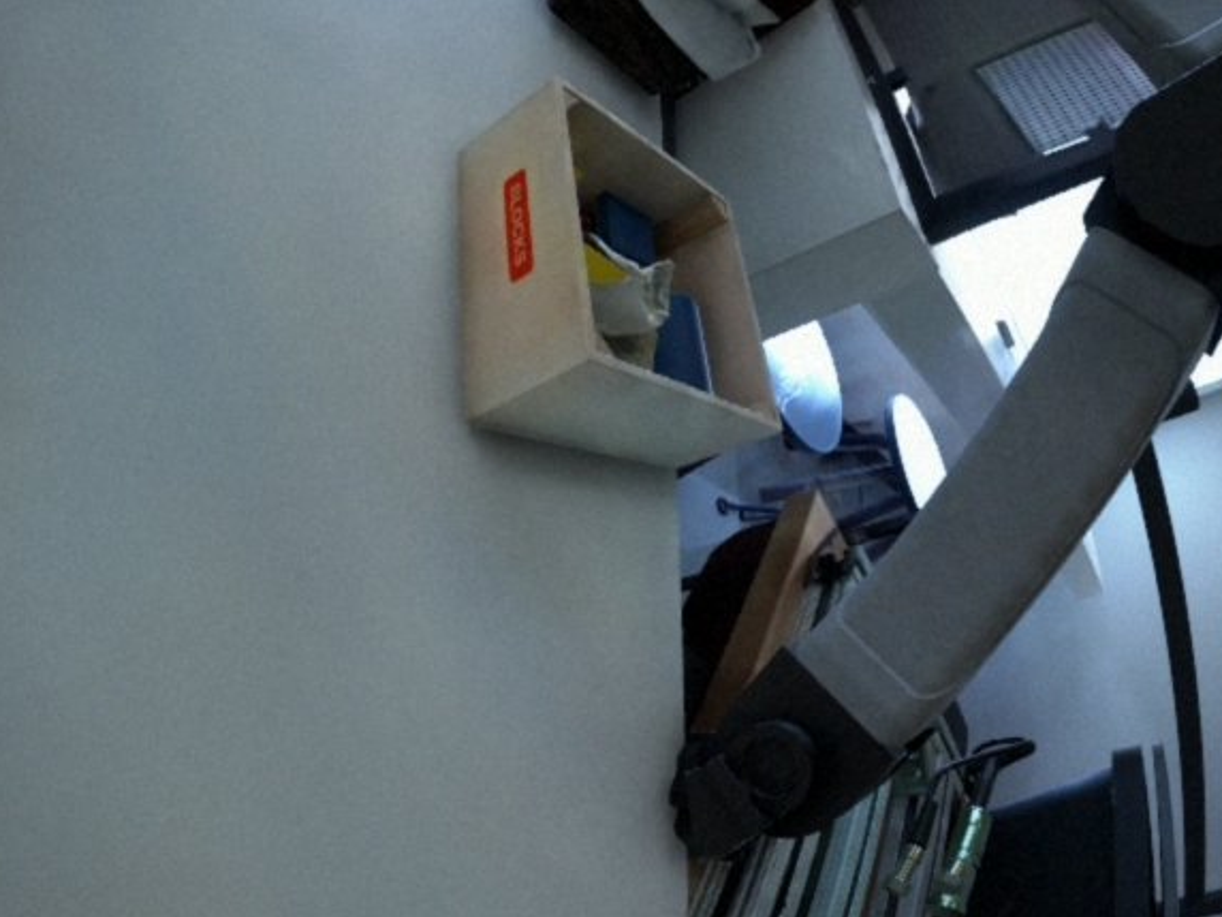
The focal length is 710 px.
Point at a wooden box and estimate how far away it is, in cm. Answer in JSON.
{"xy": [522, 291], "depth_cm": 24.6}
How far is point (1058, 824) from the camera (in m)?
0.47
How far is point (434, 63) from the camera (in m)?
0.30
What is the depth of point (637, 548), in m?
0.31
